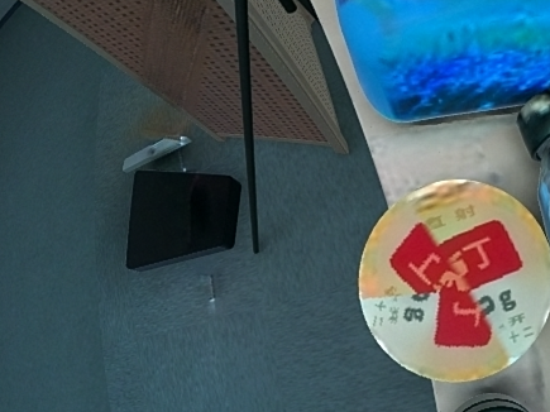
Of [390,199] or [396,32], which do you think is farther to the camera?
[390,199]

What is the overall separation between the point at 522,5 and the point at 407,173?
0.096m

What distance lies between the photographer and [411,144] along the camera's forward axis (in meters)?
0.181

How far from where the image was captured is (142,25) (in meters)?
0.656

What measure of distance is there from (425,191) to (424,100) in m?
0.042

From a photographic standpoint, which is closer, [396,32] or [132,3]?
[396,32]

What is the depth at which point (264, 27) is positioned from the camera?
602 millimetres

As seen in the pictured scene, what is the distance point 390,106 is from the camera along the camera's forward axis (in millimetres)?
161

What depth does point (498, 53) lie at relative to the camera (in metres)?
0.118

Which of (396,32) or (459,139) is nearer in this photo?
(396,32)

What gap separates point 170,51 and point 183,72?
0.089 metres

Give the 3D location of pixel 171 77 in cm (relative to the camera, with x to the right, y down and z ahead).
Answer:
(-24.7, -31.3, 86.5)

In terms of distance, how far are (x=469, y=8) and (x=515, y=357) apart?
0.123 meters

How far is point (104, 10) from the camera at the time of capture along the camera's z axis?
24.39 inches

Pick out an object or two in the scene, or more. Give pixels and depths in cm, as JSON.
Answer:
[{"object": "tripod", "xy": [242, 39], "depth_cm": 50.8}]

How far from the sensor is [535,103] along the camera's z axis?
0.418 feet

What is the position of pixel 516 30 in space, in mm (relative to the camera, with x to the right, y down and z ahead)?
(86, -65, 109)

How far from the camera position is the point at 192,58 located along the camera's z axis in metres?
0.750
